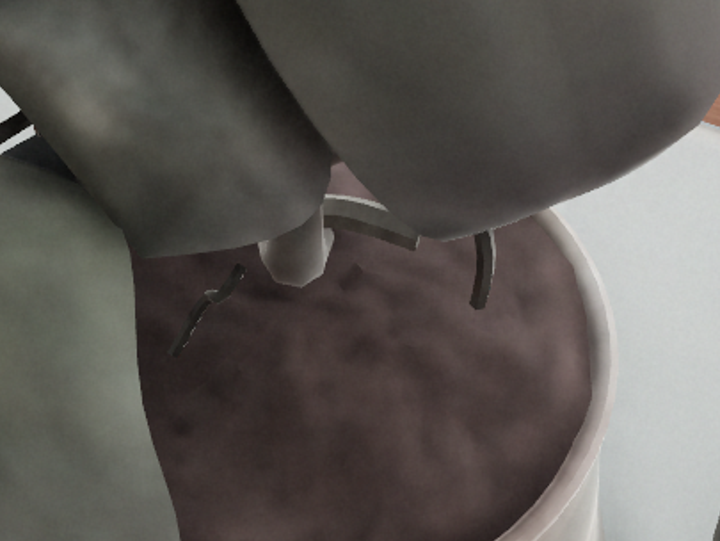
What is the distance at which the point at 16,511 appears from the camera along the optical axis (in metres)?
0.080

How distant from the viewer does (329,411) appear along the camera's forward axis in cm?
12.8

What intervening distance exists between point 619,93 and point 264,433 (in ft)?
0.203

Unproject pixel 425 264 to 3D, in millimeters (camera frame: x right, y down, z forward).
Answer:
(8, -1, 141)

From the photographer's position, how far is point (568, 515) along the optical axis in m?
0.131

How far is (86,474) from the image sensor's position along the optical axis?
0.079 meters

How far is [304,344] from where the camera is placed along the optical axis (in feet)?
0.434

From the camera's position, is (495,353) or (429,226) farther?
(495,353)

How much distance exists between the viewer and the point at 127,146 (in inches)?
3.00

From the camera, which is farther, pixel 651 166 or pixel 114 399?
pixel 651 166

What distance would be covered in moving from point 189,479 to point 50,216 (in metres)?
0.056

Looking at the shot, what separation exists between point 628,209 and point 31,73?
17.7 centimetres

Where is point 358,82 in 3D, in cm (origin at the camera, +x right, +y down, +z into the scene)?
(0.0, -1.3, 7.7)

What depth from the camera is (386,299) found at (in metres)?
0.137

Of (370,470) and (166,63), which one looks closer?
(166,63)

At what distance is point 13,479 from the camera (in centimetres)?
7.8
